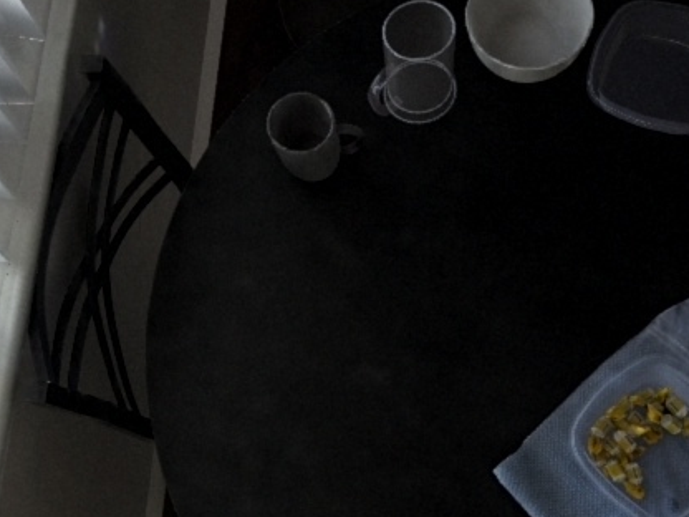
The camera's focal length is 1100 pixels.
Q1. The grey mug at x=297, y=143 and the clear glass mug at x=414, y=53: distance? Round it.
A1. approx 20 cm

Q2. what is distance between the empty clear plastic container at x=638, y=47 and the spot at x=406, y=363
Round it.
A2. They're about 53 cm apart.

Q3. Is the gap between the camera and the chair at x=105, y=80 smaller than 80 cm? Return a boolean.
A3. False

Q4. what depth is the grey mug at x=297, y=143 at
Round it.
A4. It's roughly 149 cm from the lens.

